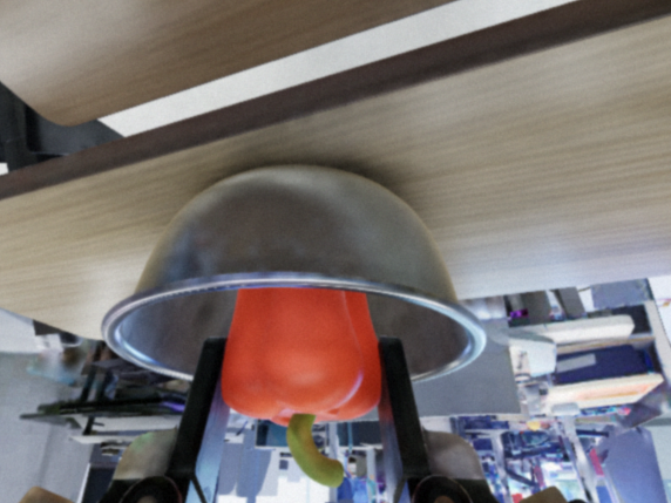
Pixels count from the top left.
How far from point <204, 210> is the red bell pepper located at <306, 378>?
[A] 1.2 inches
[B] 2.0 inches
B
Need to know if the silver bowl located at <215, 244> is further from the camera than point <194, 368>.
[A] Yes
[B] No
B
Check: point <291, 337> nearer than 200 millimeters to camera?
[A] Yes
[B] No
A
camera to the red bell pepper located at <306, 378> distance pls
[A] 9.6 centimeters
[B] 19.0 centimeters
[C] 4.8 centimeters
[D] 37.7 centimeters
A
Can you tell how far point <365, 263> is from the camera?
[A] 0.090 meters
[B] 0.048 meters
A
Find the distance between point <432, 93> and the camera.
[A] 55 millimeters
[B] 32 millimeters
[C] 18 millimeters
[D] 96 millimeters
D
